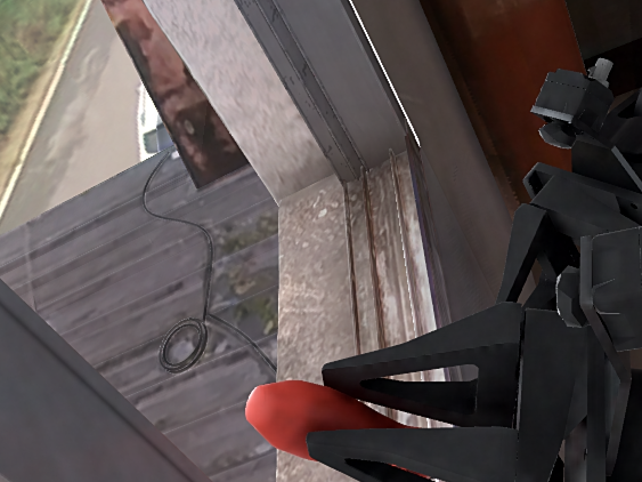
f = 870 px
Find the depth of the spot at pixel x=586, y=98. Reply in plain English. It's about 15.8 inches away.
From the camera, how far is the spot at pixel x=550, y=147? Reply in plain English. The spot at pixel x=550, y=147 sits about 61.6 inches away.
What distance is the spot at pixel x=582, y=250 from the camera at? Reply in plain English. Around 9.6 inches.
Tell me which of the spot at pixel x=488, y=270 and the spot at pixel x=639, y=383 sits nearer to the lens. Reply in plain English. The spot at pixel x=639, y=383 is nearer.
